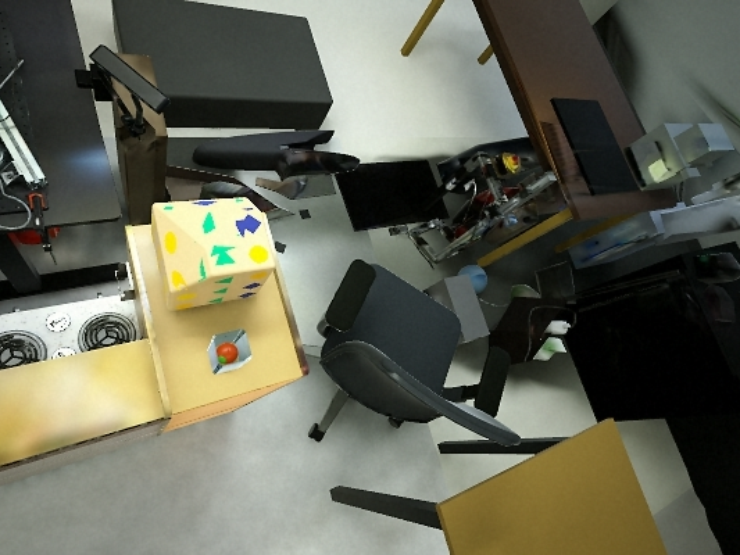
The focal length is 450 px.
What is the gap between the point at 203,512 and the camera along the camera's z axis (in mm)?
1669

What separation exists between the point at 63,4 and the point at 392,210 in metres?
1.60

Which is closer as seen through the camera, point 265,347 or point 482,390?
point 265,347

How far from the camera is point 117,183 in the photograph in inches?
76.00

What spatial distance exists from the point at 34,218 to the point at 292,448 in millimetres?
1250

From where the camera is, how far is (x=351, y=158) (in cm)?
233.9

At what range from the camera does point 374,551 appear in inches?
73.61

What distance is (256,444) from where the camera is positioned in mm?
1818

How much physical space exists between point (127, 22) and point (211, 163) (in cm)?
65.0

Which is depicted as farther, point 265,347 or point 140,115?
point 140,115

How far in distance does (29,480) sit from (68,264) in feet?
2.50

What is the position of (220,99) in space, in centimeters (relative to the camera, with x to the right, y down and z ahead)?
(-66.6, -79.1, 201.4)

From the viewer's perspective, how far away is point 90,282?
1.73m

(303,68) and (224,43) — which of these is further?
(303,68)

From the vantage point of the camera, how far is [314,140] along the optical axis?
7.866 ft

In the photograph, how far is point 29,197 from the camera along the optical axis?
3.652ft

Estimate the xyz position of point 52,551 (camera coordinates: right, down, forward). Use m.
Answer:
(-1.020, 0.880, 1.465)
